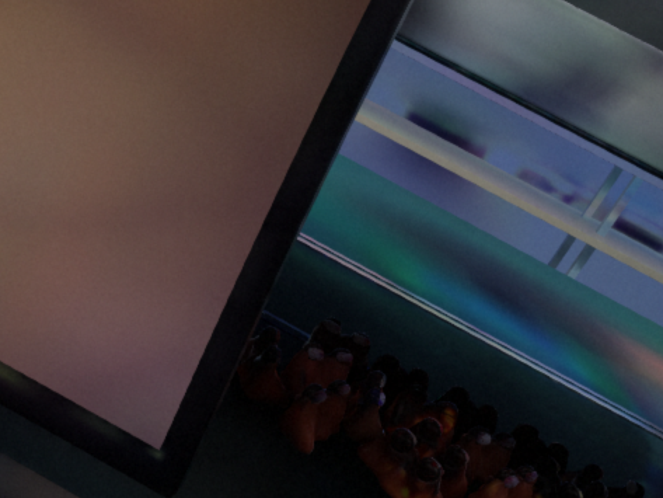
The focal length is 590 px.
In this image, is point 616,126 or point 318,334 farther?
point 318,334

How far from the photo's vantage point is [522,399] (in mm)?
761

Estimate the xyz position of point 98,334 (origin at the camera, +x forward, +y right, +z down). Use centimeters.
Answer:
(23.5, -9.3, 3.4)

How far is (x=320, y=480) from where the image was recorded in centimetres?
45.0

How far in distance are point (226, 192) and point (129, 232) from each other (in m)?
0.042

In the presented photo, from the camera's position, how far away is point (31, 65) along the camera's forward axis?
0.768ft

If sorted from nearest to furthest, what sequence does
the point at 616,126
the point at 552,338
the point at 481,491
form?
the point at 616,126 → the point at 481,491 → the point at 552,338

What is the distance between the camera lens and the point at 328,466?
469 millimetres

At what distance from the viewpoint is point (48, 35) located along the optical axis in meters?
0.233

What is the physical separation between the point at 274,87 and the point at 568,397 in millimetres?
759

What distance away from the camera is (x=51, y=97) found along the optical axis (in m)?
0.234

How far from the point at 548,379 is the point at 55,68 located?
0.807 m

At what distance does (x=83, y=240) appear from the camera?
235 millimetres

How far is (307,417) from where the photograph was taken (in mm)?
472

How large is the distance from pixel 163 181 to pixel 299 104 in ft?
0.200

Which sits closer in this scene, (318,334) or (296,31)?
(296,31)

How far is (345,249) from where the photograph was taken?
37.65 inches

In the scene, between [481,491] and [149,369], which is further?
[481,491]

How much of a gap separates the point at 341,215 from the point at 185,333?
89.1 cm

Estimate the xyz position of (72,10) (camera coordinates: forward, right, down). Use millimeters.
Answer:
(233, -101, -93)

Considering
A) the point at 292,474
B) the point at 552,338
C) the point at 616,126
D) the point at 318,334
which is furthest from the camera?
the point at 552,338

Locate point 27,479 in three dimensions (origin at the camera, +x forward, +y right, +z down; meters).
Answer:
(0.337, -0.176, 0.133)

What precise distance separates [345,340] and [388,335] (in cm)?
15.4
